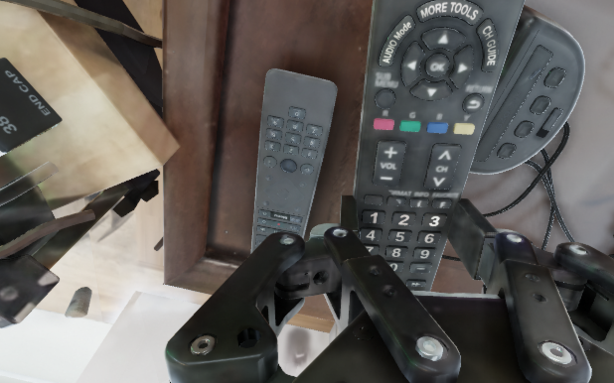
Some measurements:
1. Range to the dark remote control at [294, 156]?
Somewhere near 23.8 centimetres.
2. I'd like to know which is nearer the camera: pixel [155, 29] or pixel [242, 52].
Pixel [242, 52] sits closer.
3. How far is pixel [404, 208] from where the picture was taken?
Around 15.4 centimetres.
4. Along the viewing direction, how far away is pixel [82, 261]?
It's 138.3 centimetres away.
